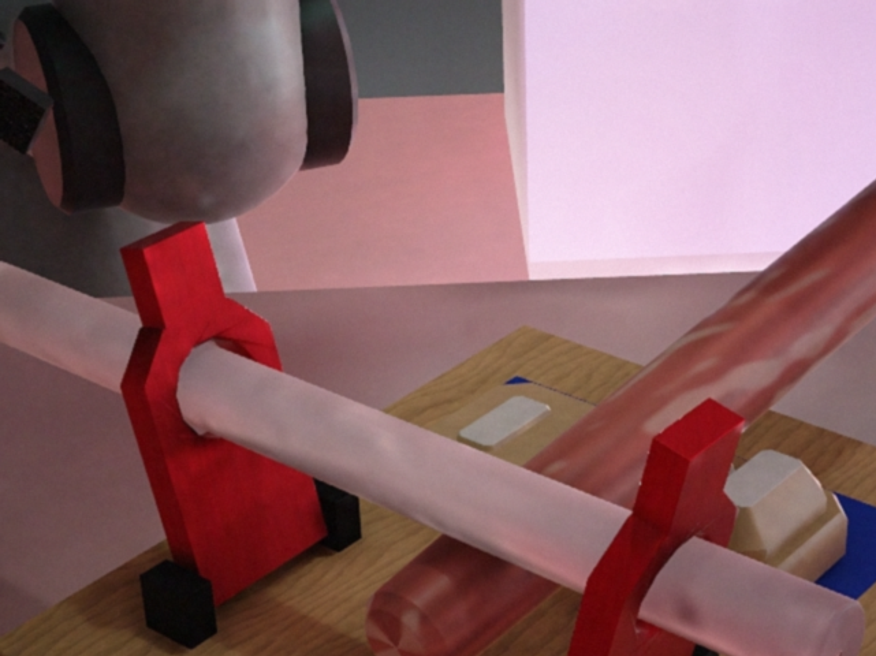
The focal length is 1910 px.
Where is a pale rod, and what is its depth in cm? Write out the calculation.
Position in the image: (550, 537)
Edges: (380, 506), (412, 424)
Size in pixels = √((412 - 380)² + (506 - 424)²) = 88 px
Physical size ≈ 2.2 cm
Depth = focal length · physical size / size in pixels = 1910 · 2.2 / 88 = 47.8 cm
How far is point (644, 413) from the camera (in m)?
0.51
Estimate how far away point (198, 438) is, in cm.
51.3
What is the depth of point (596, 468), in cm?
49.4
